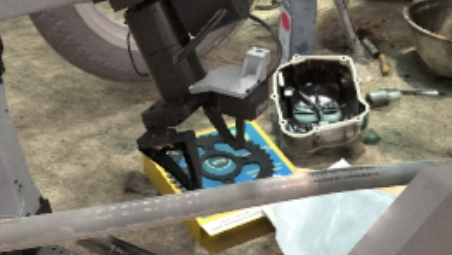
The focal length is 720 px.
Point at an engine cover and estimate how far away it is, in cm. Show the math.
Pixel: (305, 91)
Edge pixels: (275, 111), (360, 88)
Span in pixels = √((360 − 275)² + (111 − 88)²) = 88 px
Physical span ≈ 17.5 cm
Distance from the camera = focal length × physical span / span in pixels = 720 × 17.5 / 88 = 143.2 cm
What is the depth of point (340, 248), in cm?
109.4
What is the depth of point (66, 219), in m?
0.362
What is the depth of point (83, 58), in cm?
142.8
